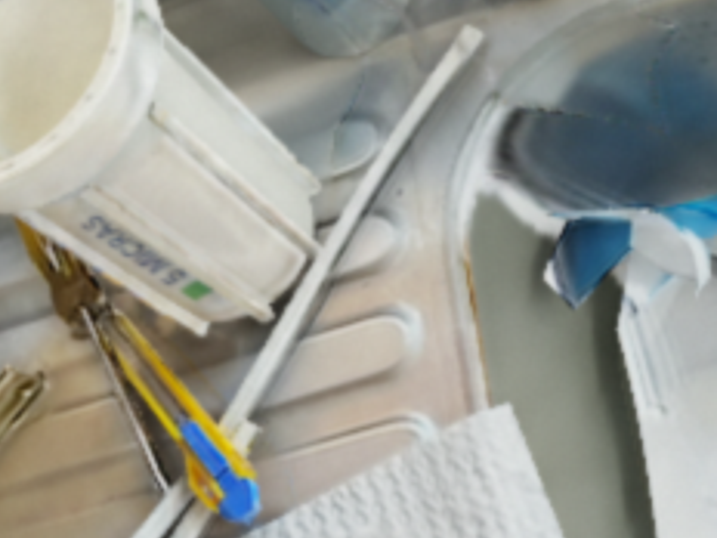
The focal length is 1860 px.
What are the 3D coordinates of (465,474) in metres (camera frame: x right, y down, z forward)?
(0.042, 0.080, 0.726)

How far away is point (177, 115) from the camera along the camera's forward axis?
2.269 ft

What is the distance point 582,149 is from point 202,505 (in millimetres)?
238

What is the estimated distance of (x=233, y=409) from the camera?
0.773 m

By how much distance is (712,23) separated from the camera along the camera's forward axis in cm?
79.1

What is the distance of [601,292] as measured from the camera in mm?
908

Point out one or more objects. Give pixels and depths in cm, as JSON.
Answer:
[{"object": "white tube", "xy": [375, 174], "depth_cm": 78.6}, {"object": "white filter housing", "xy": [38, 38], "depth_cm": 72.5}]

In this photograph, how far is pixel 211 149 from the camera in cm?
71.5

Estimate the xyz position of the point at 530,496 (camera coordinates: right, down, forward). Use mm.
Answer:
(66, 87, 716)

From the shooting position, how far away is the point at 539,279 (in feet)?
2.784

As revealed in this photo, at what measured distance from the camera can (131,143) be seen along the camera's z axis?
0.669 metres

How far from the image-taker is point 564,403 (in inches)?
32.93
